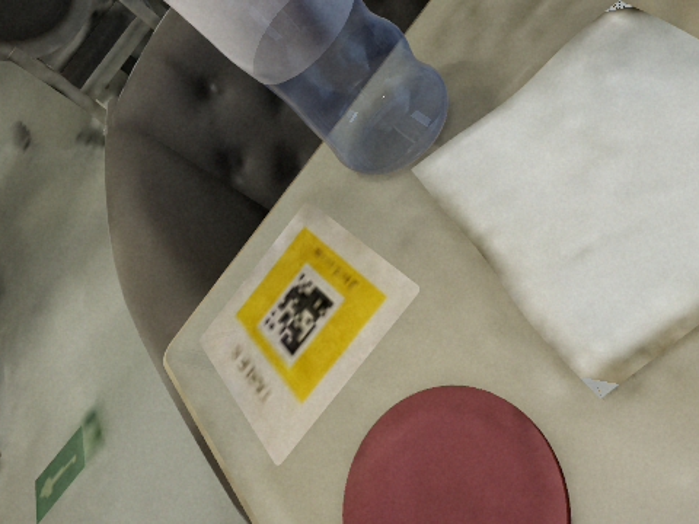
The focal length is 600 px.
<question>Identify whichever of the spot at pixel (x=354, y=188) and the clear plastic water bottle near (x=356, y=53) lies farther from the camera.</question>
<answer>The spot at pixel (x=354, y=188)</answer>
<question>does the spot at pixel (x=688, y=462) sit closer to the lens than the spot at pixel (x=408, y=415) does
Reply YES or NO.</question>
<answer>YES</answer>
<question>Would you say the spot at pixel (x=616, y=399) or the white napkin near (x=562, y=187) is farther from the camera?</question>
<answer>The white napkin near (x=562, y=187)</answer>
